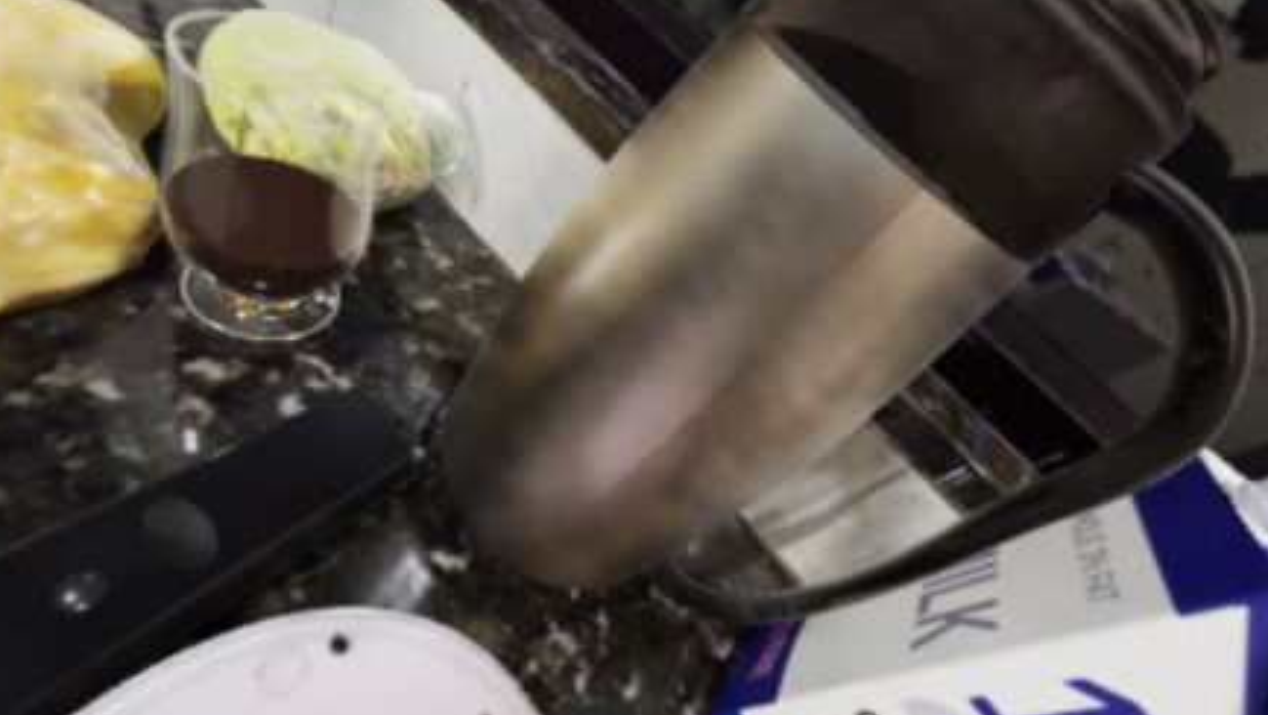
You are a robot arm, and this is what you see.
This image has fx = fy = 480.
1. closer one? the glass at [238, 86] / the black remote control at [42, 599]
the black remote control
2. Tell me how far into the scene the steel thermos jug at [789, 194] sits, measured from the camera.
approx. 108 mm
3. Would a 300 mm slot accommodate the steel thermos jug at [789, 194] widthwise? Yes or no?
yes
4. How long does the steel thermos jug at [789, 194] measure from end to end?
approx. 222 mm
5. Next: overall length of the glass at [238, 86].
approx. 129 mm
